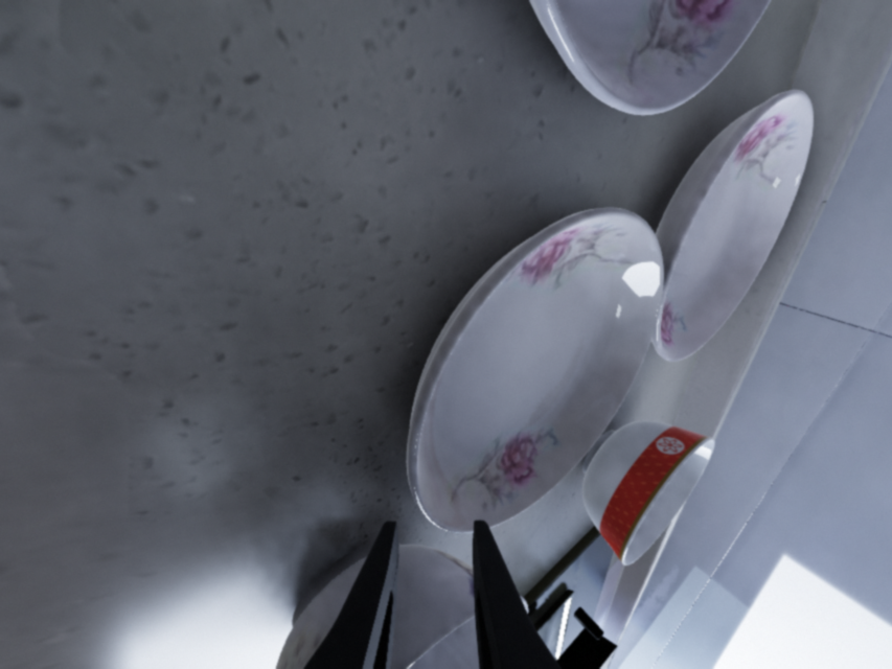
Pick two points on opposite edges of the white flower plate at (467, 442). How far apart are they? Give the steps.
Physical span ≈ 14.2 cm
Opposite edges: (428, 521), (634, 213)
Apparent span = √((634 − 428)² + (521 − 213)²) = 371 px
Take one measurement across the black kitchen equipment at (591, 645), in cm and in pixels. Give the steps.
Physical span ≈ 4.2 cm
Opposite edges: (575, 639), (614, 654)
Apparent span = √((614 − 575)² + (654 − 639)²) = 42 px
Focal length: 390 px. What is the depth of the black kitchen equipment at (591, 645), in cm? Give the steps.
Distance = focal length × physical span ÷ apparent span = 390 × 4.2 ÷ 42 = 39.0 cm
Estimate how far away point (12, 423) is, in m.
0.083
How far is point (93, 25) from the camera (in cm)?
6.7
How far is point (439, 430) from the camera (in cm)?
16.2
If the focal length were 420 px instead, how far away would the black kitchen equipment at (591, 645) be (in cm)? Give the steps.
Distance = focal length × physical span ÷ apparent span = 420 × 4.2 ÷ 42 = 42.0 cm
